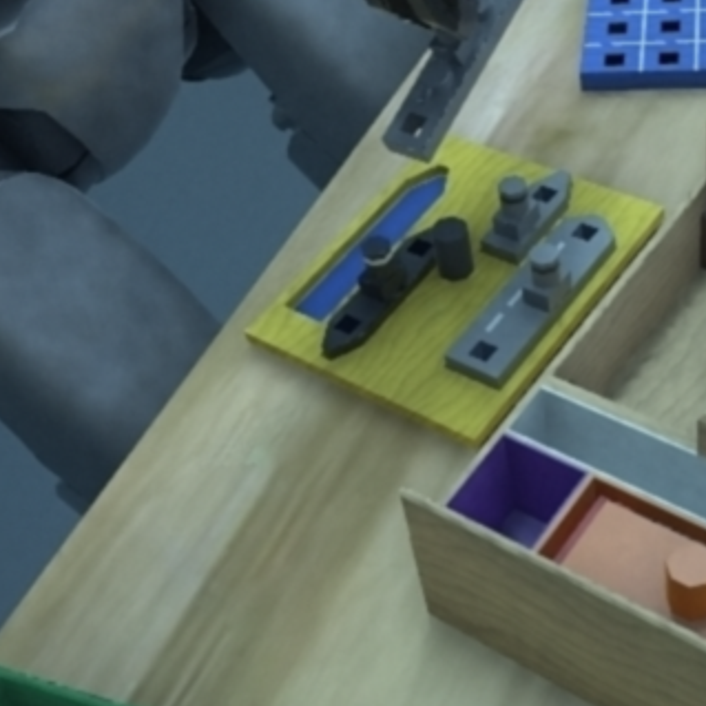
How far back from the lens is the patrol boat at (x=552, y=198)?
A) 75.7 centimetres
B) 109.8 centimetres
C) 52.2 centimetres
C
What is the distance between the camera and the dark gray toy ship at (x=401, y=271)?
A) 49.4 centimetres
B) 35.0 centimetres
A
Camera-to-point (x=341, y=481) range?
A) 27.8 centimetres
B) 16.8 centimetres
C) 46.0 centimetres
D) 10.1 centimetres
C
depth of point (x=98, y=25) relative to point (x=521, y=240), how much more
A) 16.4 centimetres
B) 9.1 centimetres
B
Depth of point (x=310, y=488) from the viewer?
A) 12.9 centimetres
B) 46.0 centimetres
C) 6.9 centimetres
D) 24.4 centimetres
B
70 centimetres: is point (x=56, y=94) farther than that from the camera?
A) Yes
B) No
B
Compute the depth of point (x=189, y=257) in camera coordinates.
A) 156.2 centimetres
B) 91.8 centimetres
A
